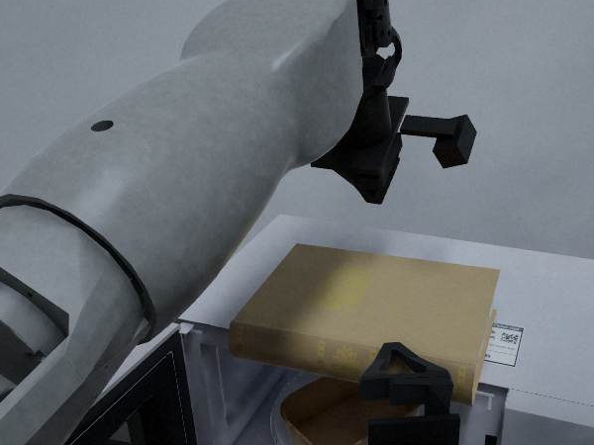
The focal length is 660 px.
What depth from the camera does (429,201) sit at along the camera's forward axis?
124.3 centimetres

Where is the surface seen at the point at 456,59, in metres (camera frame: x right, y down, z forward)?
(0.275, -0.280, 1.122)

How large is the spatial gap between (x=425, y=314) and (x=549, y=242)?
0.709 metres

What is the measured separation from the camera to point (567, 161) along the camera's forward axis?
1.138 metres

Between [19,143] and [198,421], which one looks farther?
[19,143]

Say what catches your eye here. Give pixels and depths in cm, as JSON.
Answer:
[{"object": "tan book", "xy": [419, 306], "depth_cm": 61.1}]

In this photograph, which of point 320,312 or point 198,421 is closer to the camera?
point 320,312

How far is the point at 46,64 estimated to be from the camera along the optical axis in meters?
1.356

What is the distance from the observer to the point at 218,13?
43.7 cm

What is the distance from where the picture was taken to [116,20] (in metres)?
1.274

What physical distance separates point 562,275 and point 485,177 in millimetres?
482

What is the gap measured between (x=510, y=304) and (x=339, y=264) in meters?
0.187

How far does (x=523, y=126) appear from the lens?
113.5cm

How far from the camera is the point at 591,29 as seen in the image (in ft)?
3.415

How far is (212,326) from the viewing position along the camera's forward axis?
2.279 feet

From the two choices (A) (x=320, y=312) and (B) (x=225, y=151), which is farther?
(A) (x=320, y=312)

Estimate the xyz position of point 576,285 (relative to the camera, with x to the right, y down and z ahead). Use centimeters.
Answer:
(31.1, 7.0, 71.4)

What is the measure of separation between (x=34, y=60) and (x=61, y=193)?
3.910 ft
